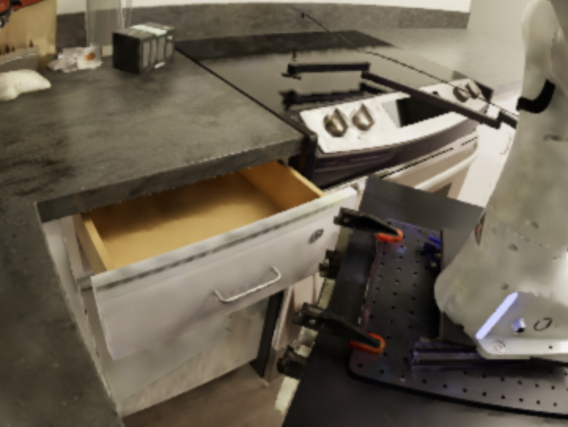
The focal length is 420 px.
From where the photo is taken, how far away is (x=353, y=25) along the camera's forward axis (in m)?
1.539

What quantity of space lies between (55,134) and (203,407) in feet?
2.968

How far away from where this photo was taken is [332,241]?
73.2 cm

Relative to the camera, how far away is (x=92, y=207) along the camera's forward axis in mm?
539

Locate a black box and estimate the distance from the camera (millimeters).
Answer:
[145, 40], 818 millimeters

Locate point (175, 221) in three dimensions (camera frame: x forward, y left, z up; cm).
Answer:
(74.9, 19.6, -1.7)

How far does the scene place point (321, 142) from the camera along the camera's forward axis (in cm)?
77.0

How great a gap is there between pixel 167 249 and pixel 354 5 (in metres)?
1.265

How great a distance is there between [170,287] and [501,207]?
40.7 cm

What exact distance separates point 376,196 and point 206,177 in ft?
1.004

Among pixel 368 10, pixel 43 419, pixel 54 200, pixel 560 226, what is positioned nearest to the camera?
pixel 43 419

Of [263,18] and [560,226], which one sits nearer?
[560,226]

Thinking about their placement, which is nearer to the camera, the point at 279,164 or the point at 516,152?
the point at 516,152

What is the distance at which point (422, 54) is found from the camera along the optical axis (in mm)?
1376

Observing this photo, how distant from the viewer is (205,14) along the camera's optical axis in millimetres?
1130

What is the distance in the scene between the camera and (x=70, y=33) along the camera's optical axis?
914mm

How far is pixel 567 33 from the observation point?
26.2cm

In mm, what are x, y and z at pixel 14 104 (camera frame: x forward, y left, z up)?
(669, 515, 189)
